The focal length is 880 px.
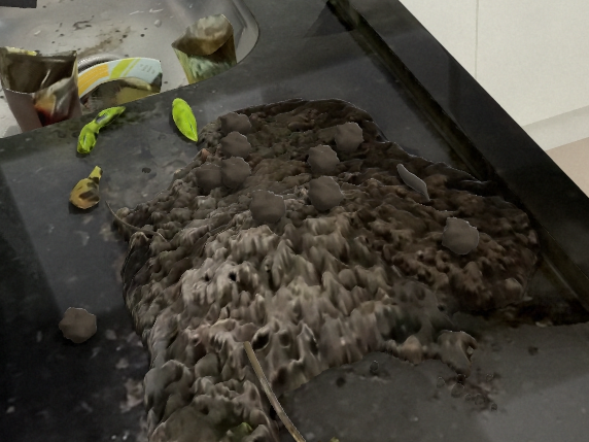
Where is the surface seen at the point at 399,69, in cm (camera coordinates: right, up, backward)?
(9.0, 13.0, -75.7)

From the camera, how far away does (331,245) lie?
566 mm

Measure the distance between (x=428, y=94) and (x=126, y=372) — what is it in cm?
32.7

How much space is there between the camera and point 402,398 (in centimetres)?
52.6

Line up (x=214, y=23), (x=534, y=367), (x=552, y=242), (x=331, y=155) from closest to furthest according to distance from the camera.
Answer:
(x=534, y=367) → (x=552, y=242) → (x=331, y=155) → (x=214, y=23)

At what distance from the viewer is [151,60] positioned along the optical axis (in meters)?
1.03

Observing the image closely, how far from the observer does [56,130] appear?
76.5 cm

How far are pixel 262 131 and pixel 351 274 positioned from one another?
194mm

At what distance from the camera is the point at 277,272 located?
55.5cm

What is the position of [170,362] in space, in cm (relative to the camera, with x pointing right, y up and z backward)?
(-7.6, -8.6, -53.9)

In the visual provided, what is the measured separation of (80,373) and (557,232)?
321 mm

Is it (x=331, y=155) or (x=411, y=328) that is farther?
(x=331, y=155)

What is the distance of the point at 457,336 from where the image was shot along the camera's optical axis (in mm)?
540

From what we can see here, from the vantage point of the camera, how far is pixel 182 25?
110.8cm

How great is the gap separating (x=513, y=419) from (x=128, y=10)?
2.753 ft

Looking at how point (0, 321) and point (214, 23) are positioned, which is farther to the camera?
point (214, 23)

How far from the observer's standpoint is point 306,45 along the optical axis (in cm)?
81.9

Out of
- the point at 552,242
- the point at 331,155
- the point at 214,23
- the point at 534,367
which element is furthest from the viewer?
the point at 214,23

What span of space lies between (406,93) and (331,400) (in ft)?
1.03

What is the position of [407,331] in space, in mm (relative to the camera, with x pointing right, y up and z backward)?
(69, -67, -550)

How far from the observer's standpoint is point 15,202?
698mm

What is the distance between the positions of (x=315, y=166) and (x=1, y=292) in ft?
0.80
